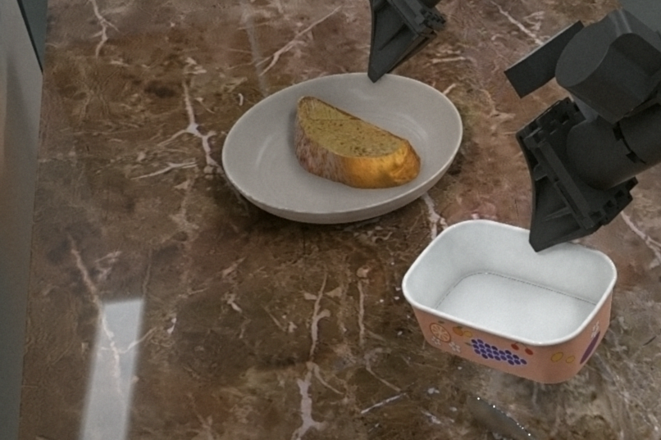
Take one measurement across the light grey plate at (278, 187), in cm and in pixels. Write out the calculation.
Actual size ≈ 25.0 cm
Edges: (224, 168), (462, 128)
Apparent size = √((462 − 224)² + (168 − 128)²) = 241 px
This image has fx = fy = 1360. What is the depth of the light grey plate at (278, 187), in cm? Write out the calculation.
Distance from the camera = focal length × actual size / apparent size = 1360 × 25.0 / 241 = 141.1 cm
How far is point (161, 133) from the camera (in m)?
1.53
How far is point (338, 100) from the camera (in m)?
1.52
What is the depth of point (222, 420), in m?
1.15
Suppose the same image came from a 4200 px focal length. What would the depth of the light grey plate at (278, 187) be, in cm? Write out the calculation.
Distance from the camera = focal length × actual size / apparent size = 4200 × 25.0 / 241 = 435.7 cm
